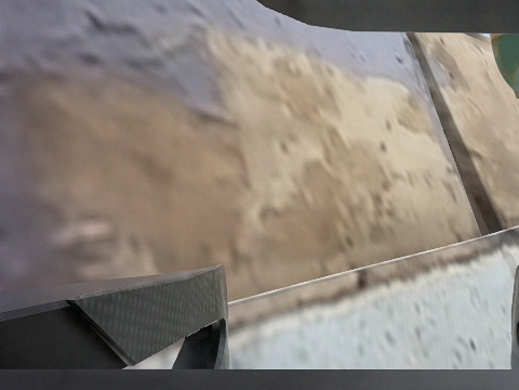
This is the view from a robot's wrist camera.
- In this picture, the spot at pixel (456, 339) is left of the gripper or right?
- Measured against the claw, the spot at pixel (456, 339) lies right.
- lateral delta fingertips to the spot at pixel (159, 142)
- Lining my fingers up with the spot at pixel (159, 142) takes a sideways move of 9.0 cm to the left.
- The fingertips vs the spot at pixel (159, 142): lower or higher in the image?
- The fingertips are lower in the image.
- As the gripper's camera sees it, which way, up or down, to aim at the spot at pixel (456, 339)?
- For the jaws to point directly at the spot at pixel (456, 339), the camera frame direction is down.
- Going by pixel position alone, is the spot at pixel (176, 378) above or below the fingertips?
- The spot at pixel (176, 378) appears below the fingertips in the image.
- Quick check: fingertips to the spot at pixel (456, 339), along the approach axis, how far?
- Moving straight along its axis, the tool tip reaches the level of the spot at pixel (456, 339) after 20.2 cm.
